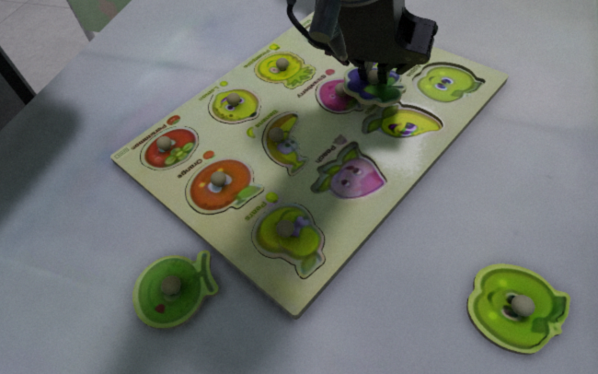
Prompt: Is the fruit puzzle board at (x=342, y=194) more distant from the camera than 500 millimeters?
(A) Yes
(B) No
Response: (B) No

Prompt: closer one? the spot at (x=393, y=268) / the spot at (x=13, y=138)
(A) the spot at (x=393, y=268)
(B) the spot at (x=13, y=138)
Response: (A) the spot at (x=393, y=268)

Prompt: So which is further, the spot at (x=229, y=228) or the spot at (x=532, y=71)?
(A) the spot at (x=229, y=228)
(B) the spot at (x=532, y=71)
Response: (B) the spot at (x=532, y=71)

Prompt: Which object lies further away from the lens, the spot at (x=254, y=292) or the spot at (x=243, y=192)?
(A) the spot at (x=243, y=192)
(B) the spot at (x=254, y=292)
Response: (A) the spot at (x=243, y=192)

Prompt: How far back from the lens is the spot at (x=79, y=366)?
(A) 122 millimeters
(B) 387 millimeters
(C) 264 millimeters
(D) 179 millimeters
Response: (C) 264 millimeters

